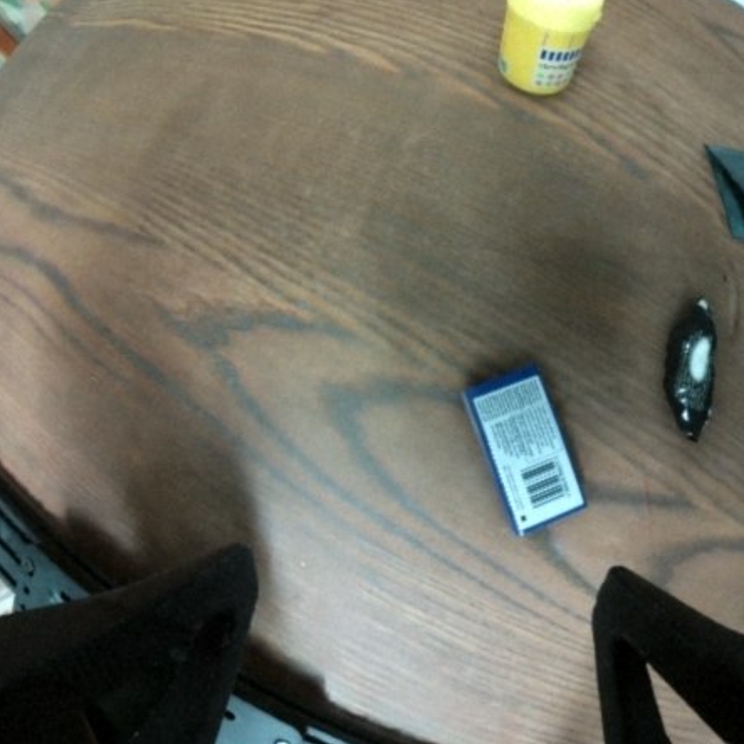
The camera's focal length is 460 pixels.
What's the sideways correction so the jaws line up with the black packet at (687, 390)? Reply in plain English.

Lining my fingers up with the black packet at (687, 390) takes a sideways move of 13.9 cm to the right.

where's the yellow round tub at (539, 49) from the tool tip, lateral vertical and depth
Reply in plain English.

Seen from the gripper's frame, the fingertips reach the yellow round tub at (539, 49) by moving 5.9 cm to the right, 18.9 cm up and 20.7 cm forward.

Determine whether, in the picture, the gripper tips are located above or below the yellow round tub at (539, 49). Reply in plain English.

The gripper tips appear below the yellow round tub at (539, 49) in the picture.

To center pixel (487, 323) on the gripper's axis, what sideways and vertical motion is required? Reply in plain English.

The sideways and vertical offset from the gripper's axis to pixel (487, 323) is 2.6 cm to the right and 2.0 cm up.

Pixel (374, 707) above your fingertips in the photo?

No.

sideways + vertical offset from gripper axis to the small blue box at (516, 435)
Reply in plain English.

To line the gripper up with the small blue box at (516, 435) in its own frame, it should move 3.8 cm to the right and 2.4 cm down.

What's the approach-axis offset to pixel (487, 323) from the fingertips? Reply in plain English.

The approach-axis offset between the TCP and pixel (487, 323) is 17.4 cm.

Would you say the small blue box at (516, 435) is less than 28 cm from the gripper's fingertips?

yes

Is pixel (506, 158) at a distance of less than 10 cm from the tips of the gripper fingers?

no

